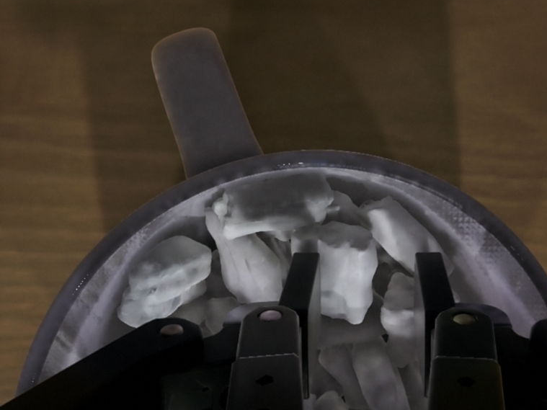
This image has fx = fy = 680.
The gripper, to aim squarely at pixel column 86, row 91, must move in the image up.
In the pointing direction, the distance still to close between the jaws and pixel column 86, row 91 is 4.5cm.
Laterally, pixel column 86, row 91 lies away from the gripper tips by 9.2cm to the left.
